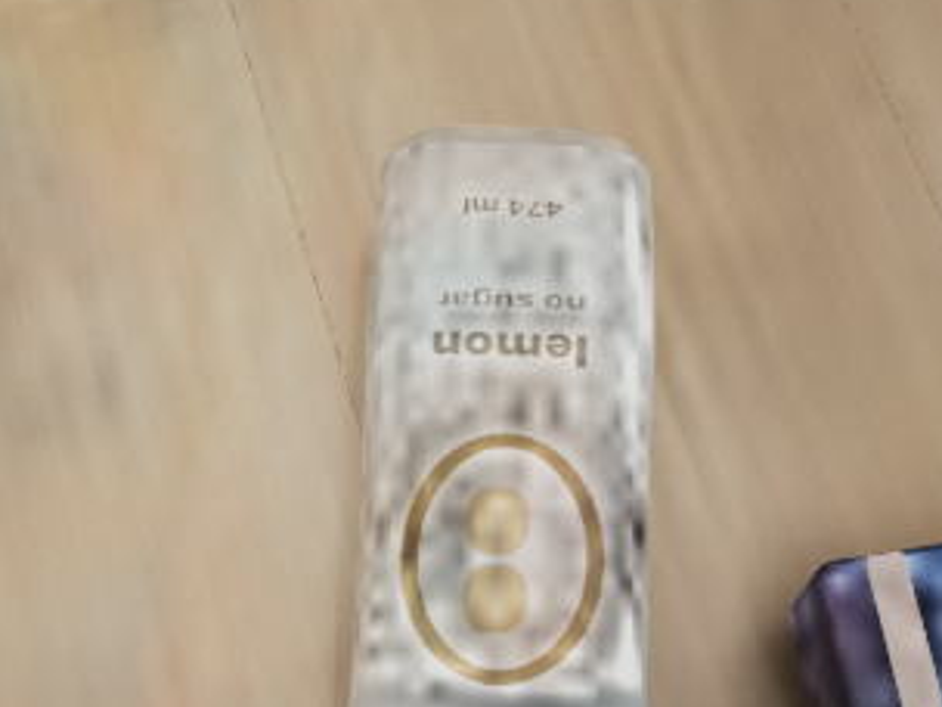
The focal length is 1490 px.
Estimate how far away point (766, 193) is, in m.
0.371
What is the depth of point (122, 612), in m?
0.331
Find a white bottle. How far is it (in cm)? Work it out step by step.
Position in the image: (525, 699)
Edge pixels: (353, 628), (647, 630)
Apparent span = sqrt((647 - 353)^2 + (630 - 628)^2) = 294 px
Actual span: about 5.6 cm
Distance from the camera = focal length * actual span / apparent span = 1490 * 5.6 / 294 = 28.4 cm
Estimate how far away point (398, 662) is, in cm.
27.4
